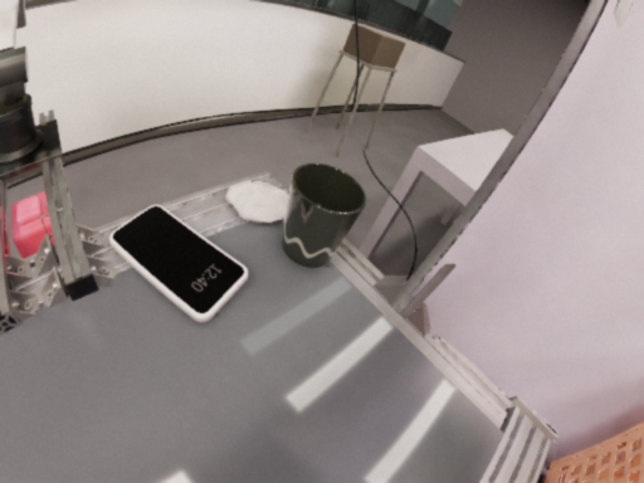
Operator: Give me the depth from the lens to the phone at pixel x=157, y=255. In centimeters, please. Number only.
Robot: 29.6
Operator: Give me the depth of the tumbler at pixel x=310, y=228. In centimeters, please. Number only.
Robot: 31.2
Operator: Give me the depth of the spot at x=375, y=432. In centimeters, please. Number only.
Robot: 25.1
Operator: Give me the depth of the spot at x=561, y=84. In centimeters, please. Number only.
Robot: 16.5
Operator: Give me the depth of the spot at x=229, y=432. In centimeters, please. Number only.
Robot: 21.5
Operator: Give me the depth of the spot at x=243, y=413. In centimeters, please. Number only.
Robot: 23.1
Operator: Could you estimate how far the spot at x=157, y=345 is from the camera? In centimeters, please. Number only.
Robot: 24.5
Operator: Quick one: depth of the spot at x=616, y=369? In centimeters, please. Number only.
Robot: 21.0
